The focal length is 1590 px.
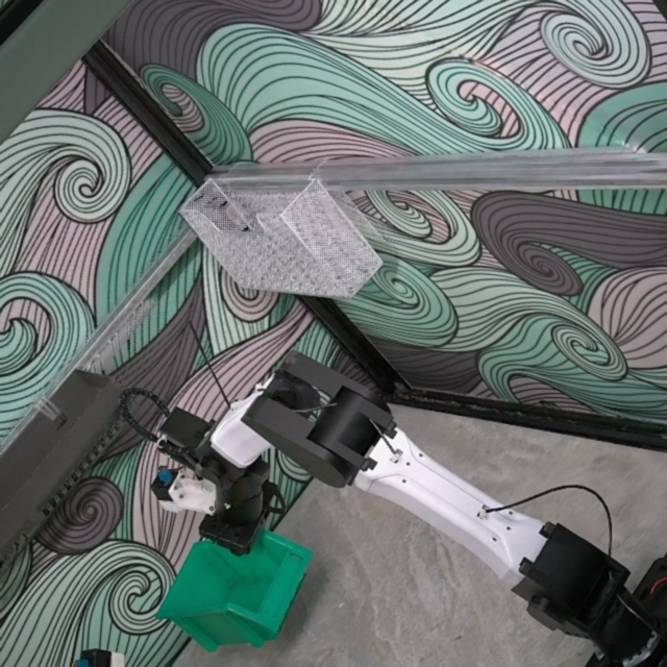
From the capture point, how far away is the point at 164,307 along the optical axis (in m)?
2.199

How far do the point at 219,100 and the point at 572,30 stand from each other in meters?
0.687

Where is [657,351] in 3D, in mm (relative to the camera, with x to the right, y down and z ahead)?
(371, 21, 1823)

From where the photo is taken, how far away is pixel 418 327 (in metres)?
2.196

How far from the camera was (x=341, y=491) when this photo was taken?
7.273ft

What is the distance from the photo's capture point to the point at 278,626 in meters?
1.916

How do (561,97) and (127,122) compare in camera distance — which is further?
(127,122)

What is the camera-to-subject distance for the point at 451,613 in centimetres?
187.4

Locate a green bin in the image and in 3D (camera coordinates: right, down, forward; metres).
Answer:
(213, 584), at (-0.157, 0.327, 2.078)

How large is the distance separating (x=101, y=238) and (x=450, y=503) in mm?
764

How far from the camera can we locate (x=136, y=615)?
2.210 metres

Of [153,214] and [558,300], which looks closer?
[558,300]

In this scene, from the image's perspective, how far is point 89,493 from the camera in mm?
2163

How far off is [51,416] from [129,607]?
0.311 m

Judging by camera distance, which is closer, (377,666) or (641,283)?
(641,283)

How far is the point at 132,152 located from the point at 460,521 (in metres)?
0.822

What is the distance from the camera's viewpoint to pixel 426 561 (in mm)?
1976

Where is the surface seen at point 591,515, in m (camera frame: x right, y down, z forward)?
(0.297, 0.210, 1.834)
